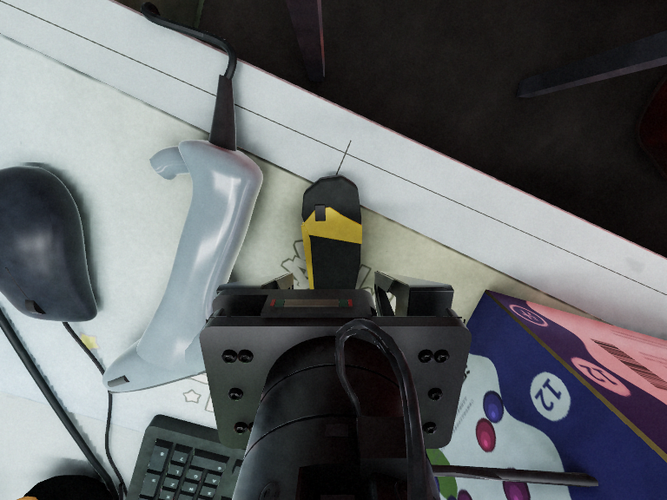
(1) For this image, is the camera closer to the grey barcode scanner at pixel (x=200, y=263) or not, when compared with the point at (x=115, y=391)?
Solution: yes
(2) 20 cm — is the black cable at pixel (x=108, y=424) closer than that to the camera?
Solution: no
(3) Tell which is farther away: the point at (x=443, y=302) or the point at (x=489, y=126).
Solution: The more distant is the point at (x=489, y=126).
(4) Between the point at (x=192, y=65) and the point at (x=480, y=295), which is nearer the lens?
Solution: The point at (x=192, y=65) is closer to the camera.
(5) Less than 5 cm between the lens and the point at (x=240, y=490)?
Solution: no
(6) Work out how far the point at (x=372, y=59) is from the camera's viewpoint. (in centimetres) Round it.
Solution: I'd say 82 cm.
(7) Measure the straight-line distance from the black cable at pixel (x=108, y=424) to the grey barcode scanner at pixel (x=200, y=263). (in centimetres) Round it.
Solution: Approximately 24 cm.
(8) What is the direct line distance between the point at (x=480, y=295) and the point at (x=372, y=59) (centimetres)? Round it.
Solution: They're about 82 cm apart.
